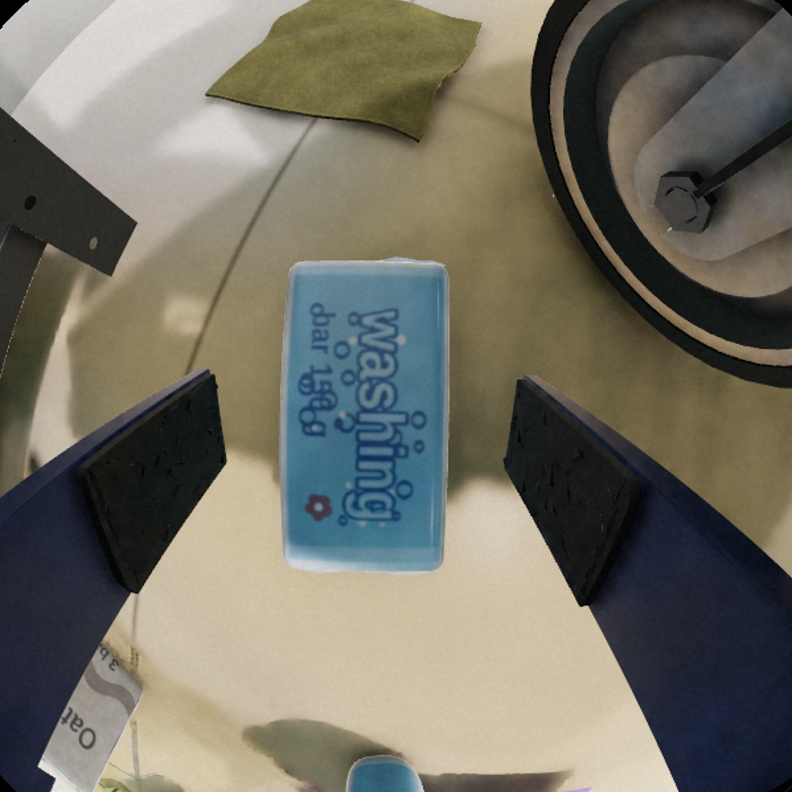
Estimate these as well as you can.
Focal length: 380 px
1. To center the gripper on the olive green cloth at column 295, row 76, go left or right? Reply in plain English.
Left, that's it.
2. from the fingertips, is the light blue pack at column 365, row 336 under 40 mm away
(yes/no)
yes
3. Robot, is pixel column 640, row 135 under 300 mm from your finger tips? (yes/no)
yes
4. How far must the arm move sideways so the gripper is aligned with pixel column 641, row 179? I need it in millimetres. Reply in plain English.
Something like 91 mm right.
5. Up or down, going by the wrist camera, to point the end effector at the olive green cloth at column 295, row 76? Reply in plain English.
Go up.
6. So is pixel column 229, row 74 left of the fingers, or right of them? Reply in plain English.
Pretty sure it's left.
7. Which direction along the image's vertical axis must the gripper shift to point at pixel column 641, row 179? Reply in plain English.
Head up to aim at pixel column 641, row 179.
